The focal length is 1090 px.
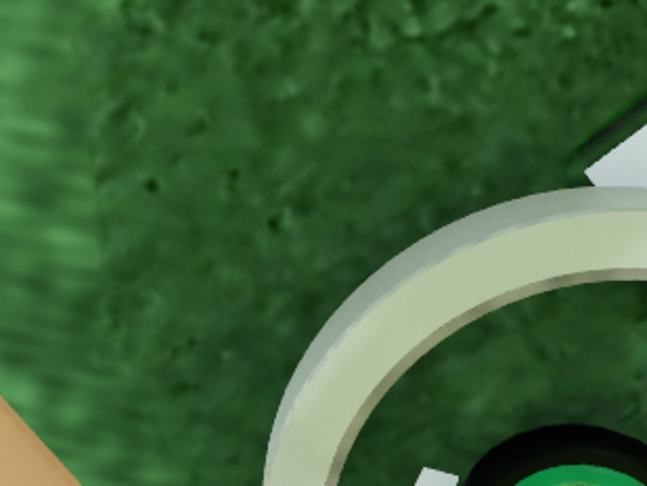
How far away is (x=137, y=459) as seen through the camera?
164mm

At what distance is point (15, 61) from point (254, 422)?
0.202 feet

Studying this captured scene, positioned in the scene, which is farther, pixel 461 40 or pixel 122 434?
pixel 122 434

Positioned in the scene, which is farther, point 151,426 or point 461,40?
point 151,426

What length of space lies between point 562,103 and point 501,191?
0.047 ft

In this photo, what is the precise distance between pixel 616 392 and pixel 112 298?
0.075 metres

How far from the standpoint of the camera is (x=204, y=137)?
0.146 m

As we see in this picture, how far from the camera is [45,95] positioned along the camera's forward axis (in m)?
0.143

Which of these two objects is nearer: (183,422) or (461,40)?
(461,40)

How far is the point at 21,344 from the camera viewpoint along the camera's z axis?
0.157 meters

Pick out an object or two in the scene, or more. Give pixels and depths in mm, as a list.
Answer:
- white tape roll (373, 342): 142 mm

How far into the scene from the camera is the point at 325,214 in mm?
150

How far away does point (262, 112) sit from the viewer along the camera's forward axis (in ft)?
0.474

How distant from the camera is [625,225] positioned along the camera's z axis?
0.137 meters

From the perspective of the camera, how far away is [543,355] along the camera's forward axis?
15.8 cm

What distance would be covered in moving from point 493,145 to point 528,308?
25mm

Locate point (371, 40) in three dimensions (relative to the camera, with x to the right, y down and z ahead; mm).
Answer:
(6, -26, 141)

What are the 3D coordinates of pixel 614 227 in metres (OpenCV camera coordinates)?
(0.037, -0.002, 0.138)
